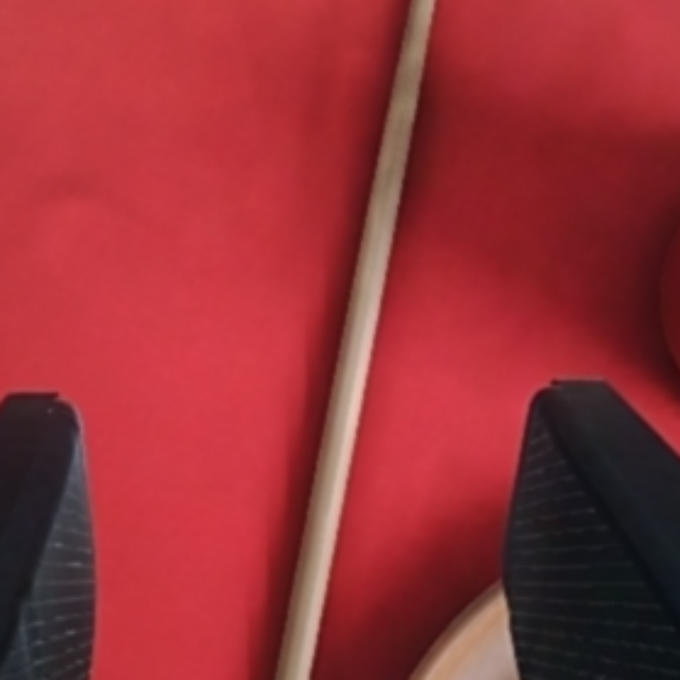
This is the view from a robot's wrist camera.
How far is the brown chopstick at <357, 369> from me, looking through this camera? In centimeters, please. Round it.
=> Estimated at 24 centimeters.
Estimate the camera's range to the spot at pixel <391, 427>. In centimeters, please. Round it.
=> About 24 centimeters from the camera.
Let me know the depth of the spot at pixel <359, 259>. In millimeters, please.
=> Close to 240 millimeters.
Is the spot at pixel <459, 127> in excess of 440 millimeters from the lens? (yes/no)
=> No.
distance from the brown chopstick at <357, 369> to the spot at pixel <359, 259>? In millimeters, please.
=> I'd say 25 millimeters.
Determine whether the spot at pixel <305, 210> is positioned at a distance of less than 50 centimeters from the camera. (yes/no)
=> Yes.
